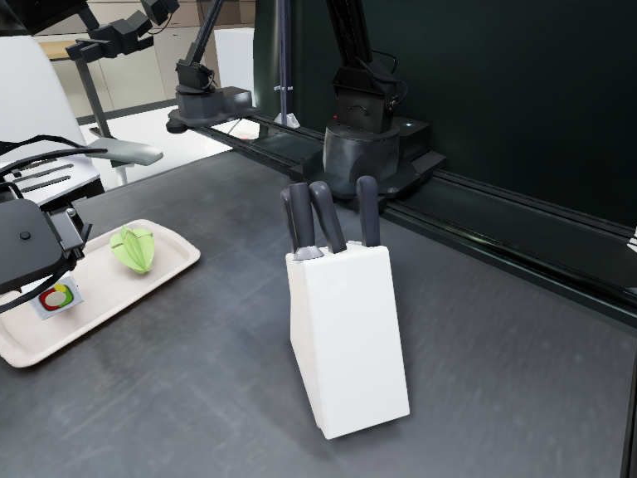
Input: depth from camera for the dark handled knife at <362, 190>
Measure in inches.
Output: Approx. 10.0 inches.
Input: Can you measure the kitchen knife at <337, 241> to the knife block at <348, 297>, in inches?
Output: Approx. 1.7 inches.
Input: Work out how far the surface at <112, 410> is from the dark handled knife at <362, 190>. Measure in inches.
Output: Approx. 11.1 inches.
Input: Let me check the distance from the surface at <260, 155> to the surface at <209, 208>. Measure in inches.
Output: Approx. 8.8 inches.
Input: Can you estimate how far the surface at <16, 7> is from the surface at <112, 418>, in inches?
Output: Approx. 11.6 inches.
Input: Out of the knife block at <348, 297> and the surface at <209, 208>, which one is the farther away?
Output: The surface at <209, 208>.
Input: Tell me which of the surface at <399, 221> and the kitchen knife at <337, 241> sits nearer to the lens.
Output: The kitchen knife at <337, 241>.
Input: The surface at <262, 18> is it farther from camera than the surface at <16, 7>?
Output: Yep.
